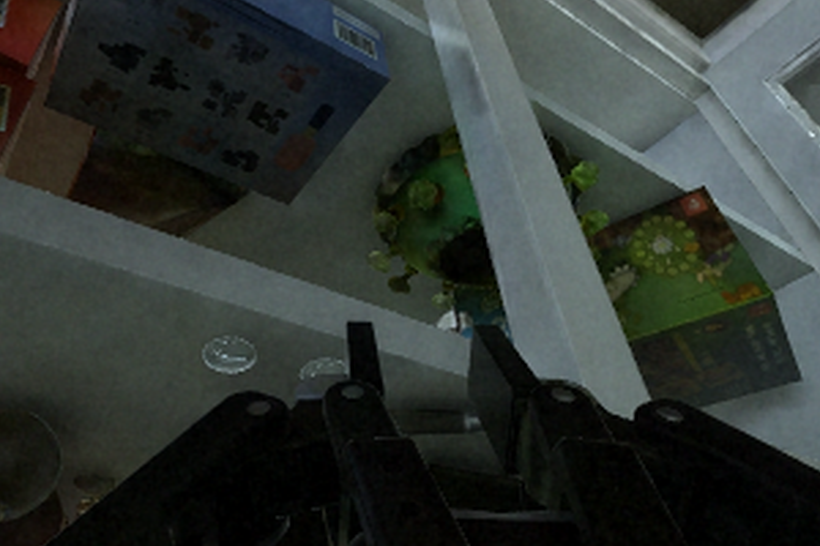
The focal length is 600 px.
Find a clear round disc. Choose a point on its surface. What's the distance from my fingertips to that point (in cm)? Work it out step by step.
Where the fingertips would meet: pixel (419, 354), depth: about 16.7 cm
Clear round disc: pixel (233, 353), depth: about 21.2 cm
Ahead = object depth - fingertip depth = 21.2 - 16.7 = 4.5 cm
Right of the fingertips: about -5.9 cm
Down from the fingertips: about 0.9 cm
Straight-line distance = sqrt(ahead^2 + right^2 + down^2) = sqrt(4.5^2 + (-5.9)^2 + 0.9^2) = 7.5 cm
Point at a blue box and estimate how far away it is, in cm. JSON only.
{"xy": [258, 105], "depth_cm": 41.2}
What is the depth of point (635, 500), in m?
0.09
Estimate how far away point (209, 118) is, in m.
0.42
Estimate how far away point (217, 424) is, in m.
0.11
